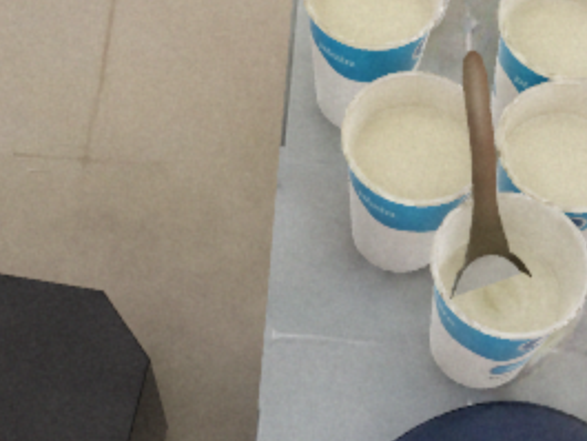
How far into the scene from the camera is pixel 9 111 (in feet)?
5.069

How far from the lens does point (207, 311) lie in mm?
1416

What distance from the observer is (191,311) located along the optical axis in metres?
1.416

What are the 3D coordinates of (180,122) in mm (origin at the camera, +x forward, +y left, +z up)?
(1541, 147, 128)

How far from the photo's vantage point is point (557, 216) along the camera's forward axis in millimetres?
506

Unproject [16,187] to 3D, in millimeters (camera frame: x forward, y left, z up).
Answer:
(1493, 347, 42)

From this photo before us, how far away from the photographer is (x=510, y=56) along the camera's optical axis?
0.556 metres

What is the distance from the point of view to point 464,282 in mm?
525

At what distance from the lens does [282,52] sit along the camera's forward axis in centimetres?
159.6

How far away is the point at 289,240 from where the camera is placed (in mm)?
599

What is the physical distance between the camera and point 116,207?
1.481 meters
